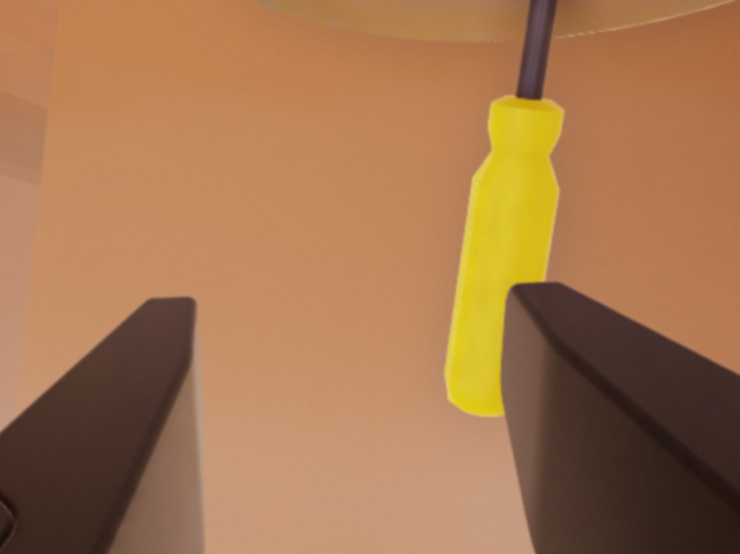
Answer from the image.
> Fingertips: closer than 4 cm to the yellow handled screwdriver? Yes or no?
no
> would 17 cm of forward travel leave the gripper short of the spot at (423, 3)
Yes or no?
no
> whats the distance gripper tips -> the spot at (439, 0)
(Unit: centimetres)
approximately 8.2 cm
> Up or down, and how much, to bring the fingers in line with the spot at (423, 3) in the wrist camera picture? (Unit: centimetres)
up: 0.7 cm
